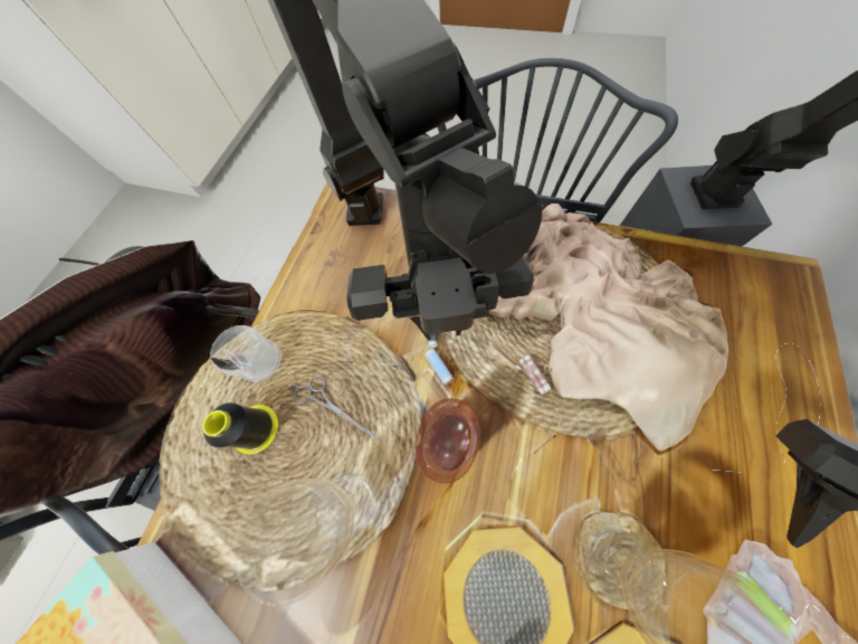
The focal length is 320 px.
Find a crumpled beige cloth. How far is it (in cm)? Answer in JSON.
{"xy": [667, 361], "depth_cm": 39.0}
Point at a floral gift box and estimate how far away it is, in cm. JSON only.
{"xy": [174, 608], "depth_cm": 34.2}
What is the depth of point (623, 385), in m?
0.407
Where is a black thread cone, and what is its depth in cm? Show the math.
Position in the image: (226, 429)
Edge pixels: (202, 425), (276, 431)
Apparent size = √((276 − 202)² + (431 − 425)²) = 74 px
Physical size ≈ 9.3 cm
Depth = focal length × physical size ÷ apparent size = 320 × 9.3 ÷ 74 = 40.2 cm
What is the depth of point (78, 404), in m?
0.575
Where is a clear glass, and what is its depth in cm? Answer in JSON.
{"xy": [280, 541], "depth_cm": 30.3}
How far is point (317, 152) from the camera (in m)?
1.771
